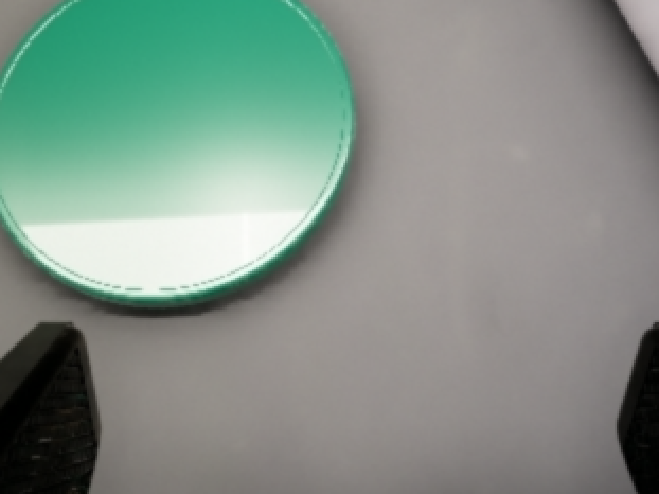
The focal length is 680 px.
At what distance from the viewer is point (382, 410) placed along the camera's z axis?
0.143 meters

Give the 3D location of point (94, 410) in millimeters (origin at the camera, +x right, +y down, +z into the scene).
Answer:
(-33, 23, 96)

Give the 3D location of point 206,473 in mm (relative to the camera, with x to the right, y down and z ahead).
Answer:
(-25, 45, 140)

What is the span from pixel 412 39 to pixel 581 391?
0.292ft

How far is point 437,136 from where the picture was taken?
0.159 meters

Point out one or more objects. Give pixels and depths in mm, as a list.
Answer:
- green lid (166, 202): 146 mm

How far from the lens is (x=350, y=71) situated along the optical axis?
0.164 meters

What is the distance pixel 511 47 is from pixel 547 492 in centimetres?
10.0

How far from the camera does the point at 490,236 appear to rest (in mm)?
152

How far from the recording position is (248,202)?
5.74 inches

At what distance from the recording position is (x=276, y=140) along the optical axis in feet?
0.491

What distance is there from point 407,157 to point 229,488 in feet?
0.265

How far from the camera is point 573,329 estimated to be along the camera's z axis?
14.7cm

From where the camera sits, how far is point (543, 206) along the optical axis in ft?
0.505
